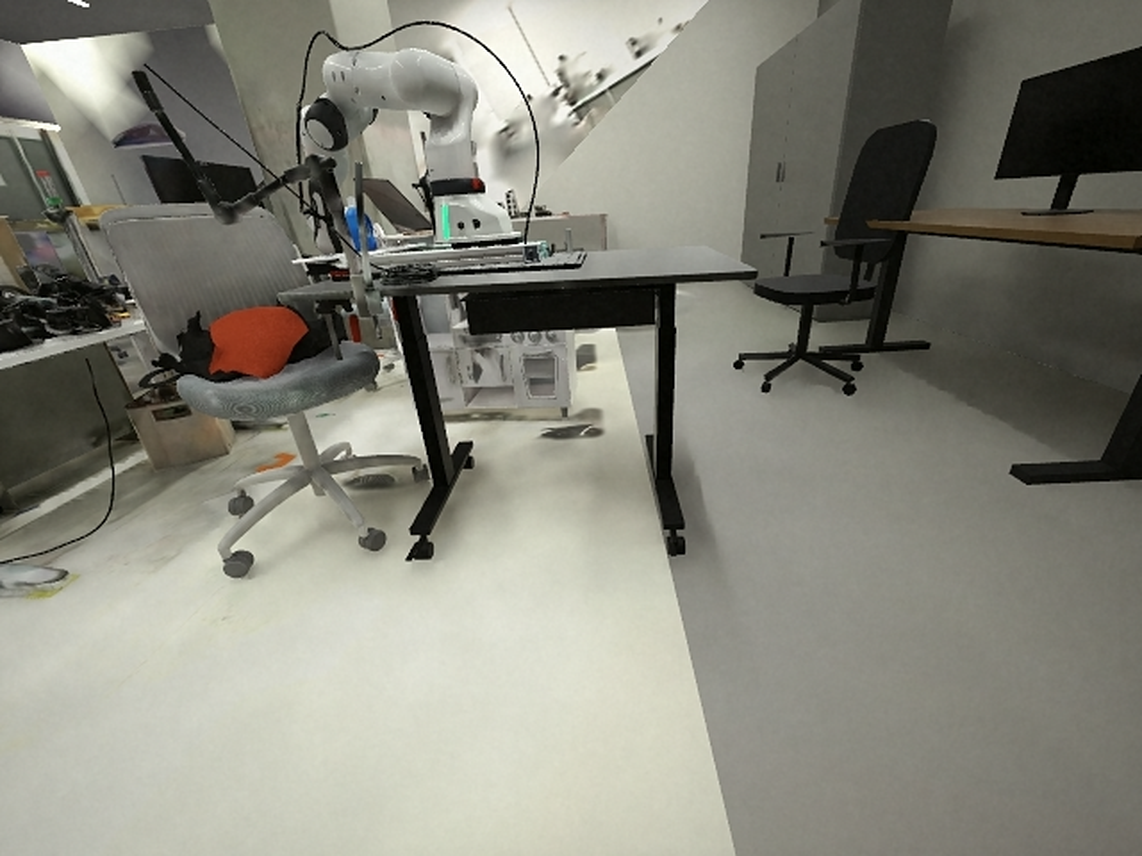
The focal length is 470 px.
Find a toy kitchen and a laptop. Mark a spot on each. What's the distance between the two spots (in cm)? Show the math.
Toy kitchen: at (552, 387), depth ≈ 209.4 cm
Laptop: at (386, 197), depth ≈ 186.3 cm
Offset in the image plane ≈ 99.0 cm
Depth offset = 209.4 − 186.3 = 23.1 cm
Distance = √(offset in the image plane² + depth offset²) = √(99.0² + 23.1²) = 101.7 cm
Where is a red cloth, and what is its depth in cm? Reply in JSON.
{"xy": [248, 337], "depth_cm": 125.8}
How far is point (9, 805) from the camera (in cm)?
84.3
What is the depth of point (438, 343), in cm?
214.6
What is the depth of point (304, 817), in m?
0.79
